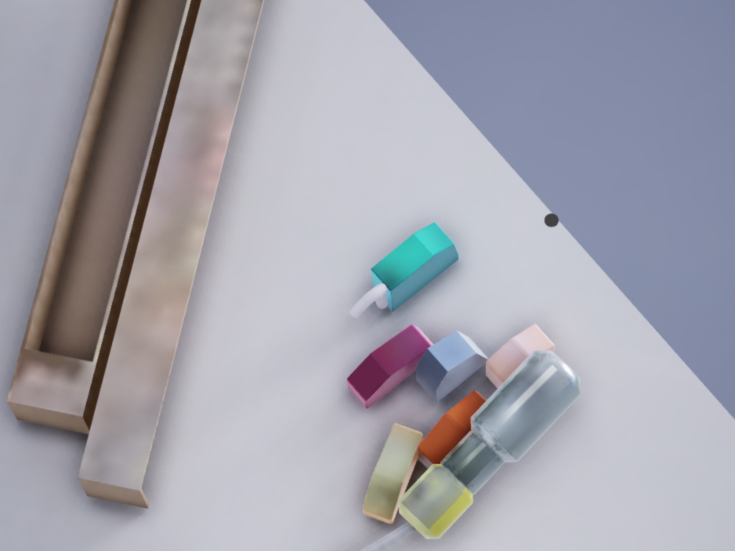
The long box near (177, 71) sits one thousand fifteen millimetres from the camera.
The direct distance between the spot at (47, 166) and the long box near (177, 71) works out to fifty-nine millimetres.
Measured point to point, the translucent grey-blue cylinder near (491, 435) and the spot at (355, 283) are ninety-one millimetres apart.
